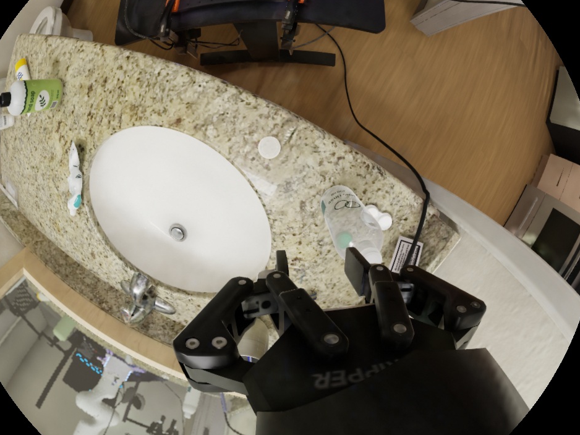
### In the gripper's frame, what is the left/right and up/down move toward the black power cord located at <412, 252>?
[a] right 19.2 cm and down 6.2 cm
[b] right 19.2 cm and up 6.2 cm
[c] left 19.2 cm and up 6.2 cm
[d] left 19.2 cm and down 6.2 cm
[a] right 19.2 cm and down 6.2 cm

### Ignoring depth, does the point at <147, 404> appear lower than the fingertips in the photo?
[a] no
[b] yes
[b] yes

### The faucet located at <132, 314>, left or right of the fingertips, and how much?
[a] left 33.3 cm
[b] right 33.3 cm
[a] left 33.3 cm

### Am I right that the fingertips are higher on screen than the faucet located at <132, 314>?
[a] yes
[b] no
[a] yes

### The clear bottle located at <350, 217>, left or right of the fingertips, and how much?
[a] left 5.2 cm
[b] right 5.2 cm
[b] right 5.2 cm

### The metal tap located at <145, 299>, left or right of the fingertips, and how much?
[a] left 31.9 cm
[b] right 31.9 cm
[a] left 31.9 cm

